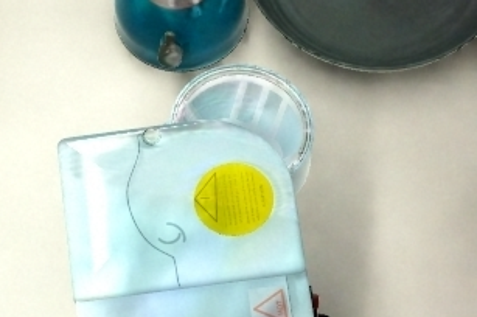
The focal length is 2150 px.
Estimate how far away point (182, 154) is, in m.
1.70
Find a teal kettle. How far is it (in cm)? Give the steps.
Location: (159, 33)
Edges: (119, 36), (242, 36)
Span in pixels = 242 - 119 = 123 px
Actual span ~ 11.2 cm
Depth = focal length * actual span / span in pixels = 2150 * 11.2 / 123 = 195.8 cm
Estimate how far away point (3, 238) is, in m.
1.92
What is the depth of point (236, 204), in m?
1.68
